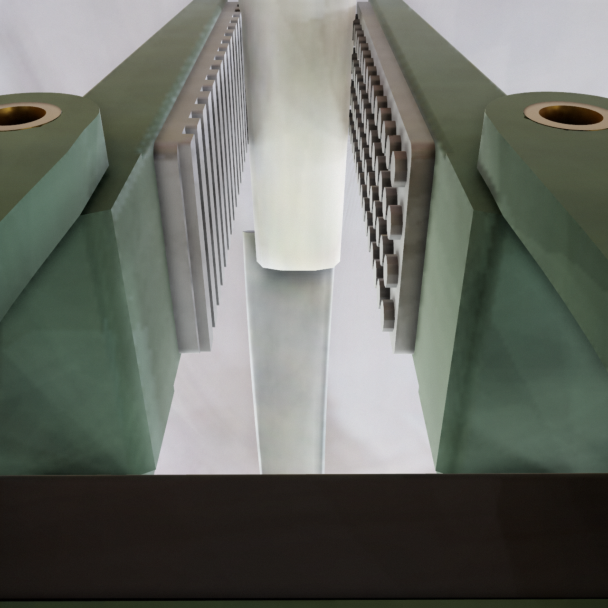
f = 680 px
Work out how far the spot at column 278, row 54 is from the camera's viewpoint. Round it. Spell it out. Four inches
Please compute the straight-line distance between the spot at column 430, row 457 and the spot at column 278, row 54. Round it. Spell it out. Six inches
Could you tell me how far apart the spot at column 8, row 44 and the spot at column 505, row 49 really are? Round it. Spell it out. Four inches
